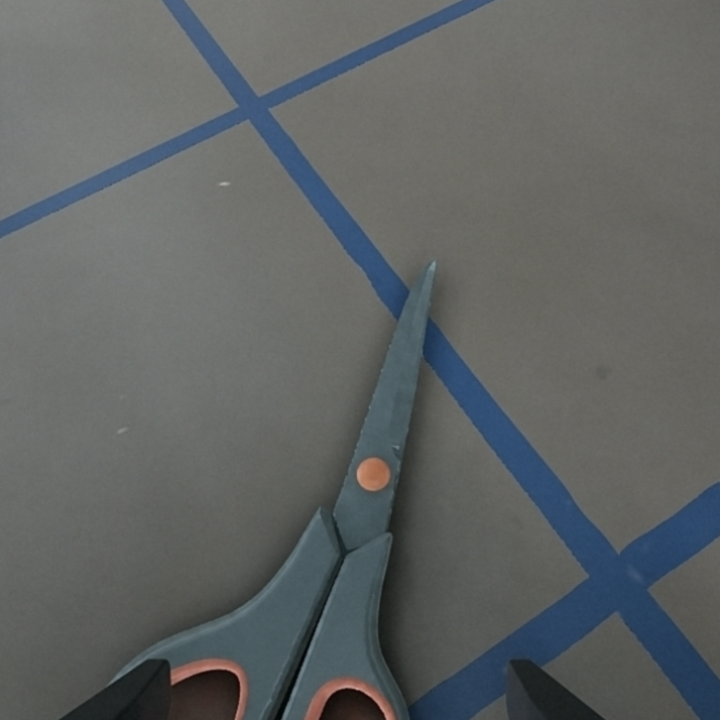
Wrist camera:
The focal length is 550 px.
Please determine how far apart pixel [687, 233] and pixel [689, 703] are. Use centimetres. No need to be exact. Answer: About 15 cm.
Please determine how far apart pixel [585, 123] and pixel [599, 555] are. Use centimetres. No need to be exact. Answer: About 17 cm.
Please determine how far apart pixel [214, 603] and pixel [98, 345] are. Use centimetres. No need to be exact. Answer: About 10 cm.
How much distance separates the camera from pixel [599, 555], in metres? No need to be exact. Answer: About 0.15 m.
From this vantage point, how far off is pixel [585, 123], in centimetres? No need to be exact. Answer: About 23 cm.
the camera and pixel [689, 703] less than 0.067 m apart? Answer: No.
